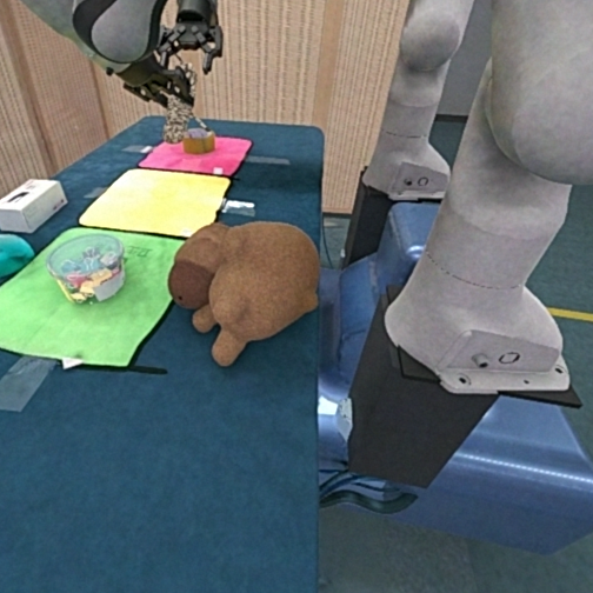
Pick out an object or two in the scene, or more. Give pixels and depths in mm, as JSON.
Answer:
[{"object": "yellow cloth", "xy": [133, 199], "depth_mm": 727}, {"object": "green cloth", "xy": [115, 332], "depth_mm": 472}, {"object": "pink cloth", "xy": [237, 147], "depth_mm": 998}, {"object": "brown plush toy", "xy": [241, 297], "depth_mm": 403}, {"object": "rope", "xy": [171, 133], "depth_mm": 615}]

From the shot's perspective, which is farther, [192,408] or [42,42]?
[42,42]

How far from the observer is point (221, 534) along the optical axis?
0.34 metres

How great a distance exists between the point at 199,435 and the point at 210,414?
2.5 centimetres

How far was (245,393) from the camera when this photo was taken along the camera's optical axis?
0.44 meters

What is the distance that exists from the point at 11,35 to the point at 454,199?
1594mm

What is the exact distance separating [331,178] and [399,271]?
4.671 ft

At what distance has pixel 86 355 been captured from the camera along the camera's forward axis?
44.1 centimetres

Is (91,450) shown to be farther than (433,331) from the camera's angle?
No

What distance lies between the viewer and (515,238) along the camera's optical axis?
0.36 meters

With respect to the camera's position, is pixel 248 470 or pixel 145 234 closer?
pixel 248 470

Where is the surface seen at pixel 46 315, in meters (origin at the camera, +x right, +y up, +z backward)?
(-0.376, -0.026, -0.475)

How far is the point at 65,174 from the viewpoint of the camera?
2.592ft

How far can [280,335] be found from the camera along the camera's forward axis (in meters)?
0.51

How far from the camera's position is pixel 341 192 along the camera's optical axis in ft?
6.62

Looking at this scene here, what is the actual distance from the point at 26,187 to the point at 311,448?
0.74m

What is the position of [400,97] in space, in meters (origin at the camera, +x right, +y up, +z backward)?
(0.224, 0.443, -0.716)

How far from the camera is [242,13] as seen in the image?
4.260 feet
